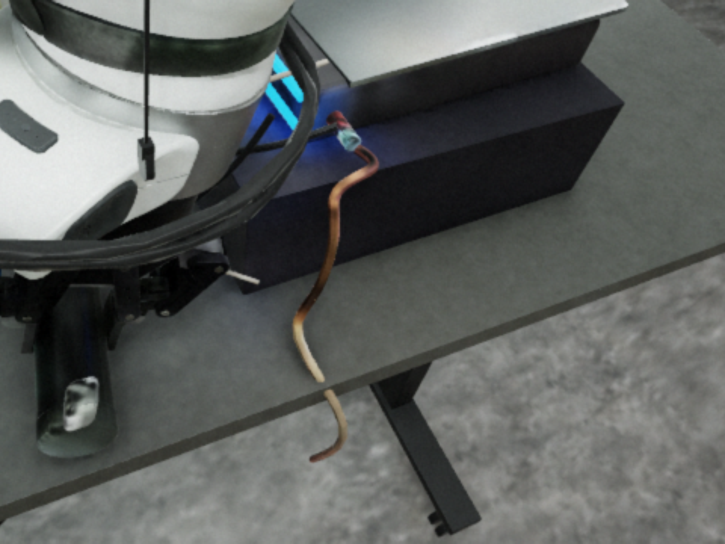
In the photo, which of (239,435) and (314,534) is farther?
(239,435)

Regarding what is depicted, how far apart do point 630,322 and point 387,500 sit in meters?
0.864

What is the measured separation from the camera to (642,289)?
1895 mm

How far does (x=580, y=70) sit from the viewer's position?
51.3 centimetres

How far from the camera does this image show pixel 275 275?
1.458ft

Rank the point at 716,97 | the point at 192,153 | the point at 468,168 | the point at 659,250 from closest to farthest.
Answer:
the point at 192,153 → the point at 468,168 → the point at 659,250 → the point at 716,97

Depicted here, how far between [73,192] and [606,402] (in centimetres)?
163.1

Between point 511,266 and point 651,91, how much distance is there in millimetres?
306

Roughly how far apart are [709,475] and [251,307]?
4.883 ft

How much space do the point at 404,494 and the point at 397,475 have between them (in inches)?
1.69

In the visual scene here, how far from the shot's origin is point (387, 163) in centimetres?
41.3

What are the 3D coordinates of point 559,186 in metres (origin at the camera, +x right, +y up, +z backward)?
(0.161, 0.070, -0.552)

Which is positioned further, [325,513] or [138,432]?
[325,513]

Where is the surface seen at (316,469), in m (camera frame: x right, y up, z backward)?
(-0.098, -0.417, -1.384)

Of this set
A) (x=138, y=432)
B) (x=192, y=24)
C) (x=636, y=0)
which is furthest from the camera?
(x=636, y=0)

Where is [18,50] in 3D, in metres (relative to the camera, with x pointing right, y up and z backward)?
(-0.108, 0.070, -0.199)

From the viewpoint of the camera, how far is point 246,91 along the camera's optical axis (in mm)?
214

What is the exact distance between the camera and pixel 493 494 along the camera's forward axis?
1.430m

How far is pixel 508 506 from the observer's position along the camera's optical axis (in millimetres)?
1420

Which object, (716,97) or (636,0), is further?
(636,0)

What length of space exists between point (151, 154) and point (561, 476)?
1485 mm

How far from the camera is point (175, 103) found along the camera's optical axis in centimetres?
19.7

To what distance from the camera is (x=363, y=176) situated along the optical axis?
369 millimetres
